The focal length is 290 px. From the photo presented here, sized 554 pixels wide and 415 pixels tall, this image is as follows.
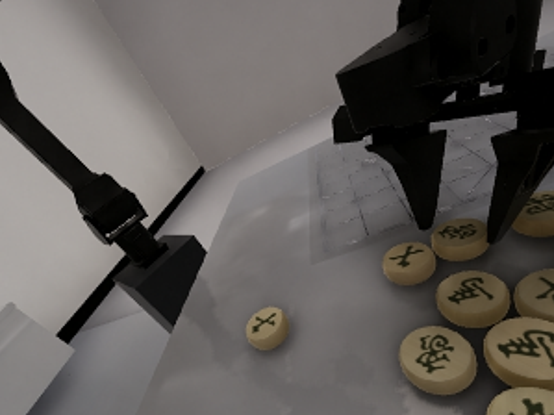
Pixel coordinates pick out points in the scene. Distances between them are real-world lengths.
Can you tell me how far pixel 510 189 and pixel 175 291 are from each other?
1.596ft

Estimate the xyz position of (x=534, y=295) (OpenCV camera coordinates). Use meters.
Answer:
(0.133, 0.051, 0.147)

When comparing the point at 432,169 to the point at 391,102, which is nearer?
the point at 391,102

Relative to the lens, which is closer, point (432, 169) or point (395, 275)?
point (395, 275)

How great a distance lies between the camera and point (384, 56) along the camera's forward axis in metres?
0.141

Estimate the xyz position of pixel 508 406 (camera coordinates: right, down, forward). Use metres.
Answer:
(0.097, 0.087, 0.108)

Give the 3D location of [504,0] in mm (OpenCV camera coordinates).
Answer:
(82, -70, 128)

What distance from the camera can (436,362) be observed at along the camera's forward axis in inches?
5.38

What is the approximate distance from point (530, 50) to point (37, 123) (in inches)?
23.04

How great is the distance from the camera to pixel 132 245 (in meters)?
0.497

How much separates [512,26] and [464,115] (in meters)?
0.067

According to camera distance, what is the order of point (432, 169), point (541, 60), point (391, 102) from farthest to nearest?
point (432, 169), point (541, 60), point (391, 102)

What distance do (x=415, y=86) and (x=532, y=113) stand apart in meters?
0.068

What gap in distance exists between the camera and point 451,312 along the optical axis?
16.1 centimetres

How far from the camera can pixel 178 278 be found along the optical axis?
1.658 ft

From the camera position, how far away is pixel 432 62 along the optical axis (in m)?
0.129

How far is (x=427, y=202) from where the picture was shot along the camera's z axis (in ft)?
0.755

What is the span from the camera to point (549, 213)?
0.629 feet

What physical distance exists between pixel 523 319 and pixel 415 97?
120 millimetres

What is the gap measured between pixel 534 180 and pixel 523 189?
0.011m

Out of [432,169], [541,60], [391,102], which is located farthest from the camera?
[432,169]

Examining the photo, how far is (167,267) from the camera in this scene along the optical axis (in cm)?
49.4
